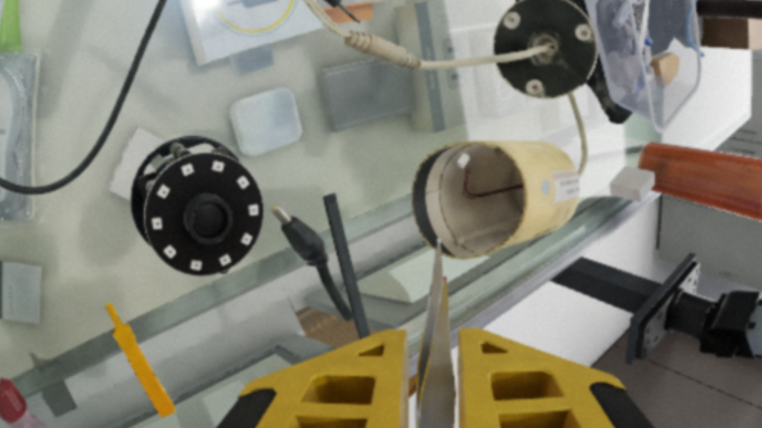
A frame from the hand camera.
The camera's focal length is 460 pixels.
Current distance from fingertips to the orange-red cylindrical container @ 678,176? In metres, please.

approx. 0.411 m

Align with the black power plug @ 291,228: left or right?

left

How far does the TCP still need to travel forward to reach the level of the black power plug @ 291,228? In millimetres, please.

approx. 115 mm

